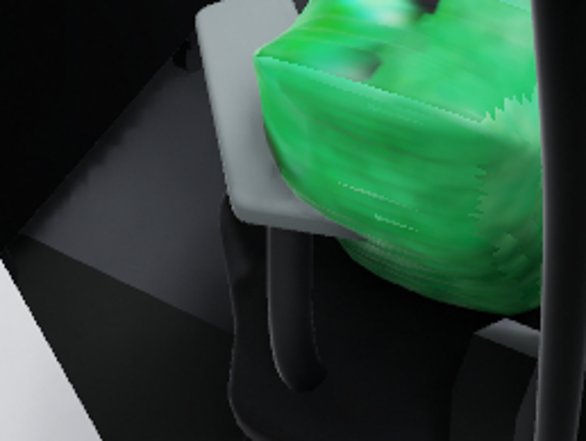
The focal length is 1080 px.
Find the distance between the spot at pixel (139, 433) and the camera. Answer in m.

1.47

Roughly how much farther back than the spot at pixel (316, 301) is the spot at pixel (137, 164) (m)?

0.77

what depth is the spot at pixel (67, 157) at
Answer in m.

1.57

Which is closer to where the photo was taken from, the spot at pixel (121, 353) or the spot at pixel (350, 348)?

spot at pixel (350, 348)

How much distance separates the camera from the spot at pixel (57, 262) (m)?

1.67

